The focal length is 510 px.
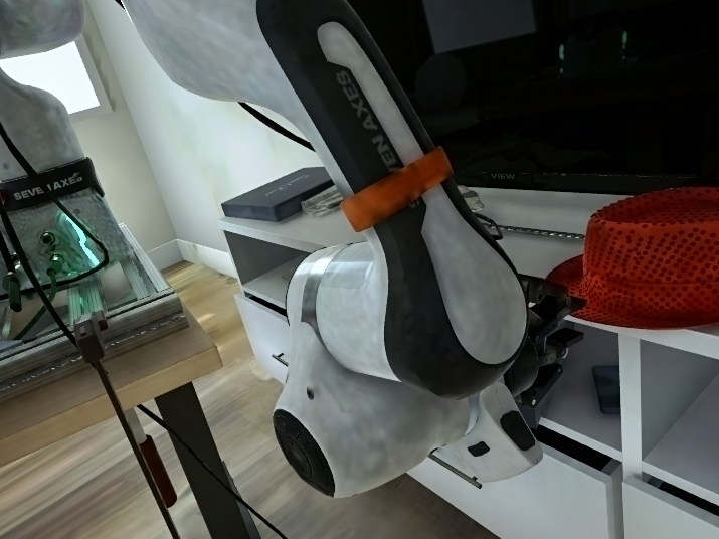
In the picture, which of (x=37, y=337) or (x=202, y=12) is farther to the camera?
(x=37, y=337)

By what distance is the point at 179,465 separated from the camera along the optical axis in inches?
55.47

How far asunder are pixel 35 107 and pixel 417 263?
0.551m

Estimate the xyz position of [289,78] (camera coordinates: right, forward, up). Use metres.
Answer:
(-0.038, 0.270, 0.101)

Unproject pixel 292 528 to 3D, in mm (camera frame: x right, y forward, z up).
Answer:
(-154, 1151, -587)

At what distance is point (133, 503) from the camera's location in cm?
130.4

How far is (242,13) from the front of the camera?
0.271m

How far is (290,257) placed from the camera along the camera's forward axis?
1558mm

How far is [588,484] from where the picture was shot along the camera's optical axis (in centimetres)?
70.3

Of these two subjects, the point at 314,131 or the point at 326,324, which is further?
the point at 326,324

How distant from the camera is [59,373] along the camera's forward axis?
0.473 m

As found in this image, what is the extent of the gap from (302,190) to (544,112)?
61.3 cm

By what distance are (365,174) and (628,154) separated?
0.653 meters

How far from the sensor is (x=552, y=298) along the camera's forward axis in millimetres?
530

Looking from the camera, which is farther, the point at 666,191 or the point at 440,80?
the point at 440,80

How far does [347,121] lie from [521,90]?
27.21 inches

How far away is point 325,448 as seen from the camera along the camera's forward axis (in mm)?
332

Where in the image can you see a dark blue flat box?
(274, 203)

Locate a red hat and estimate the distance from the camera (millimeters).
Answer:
[683, 276], 569 millimeters
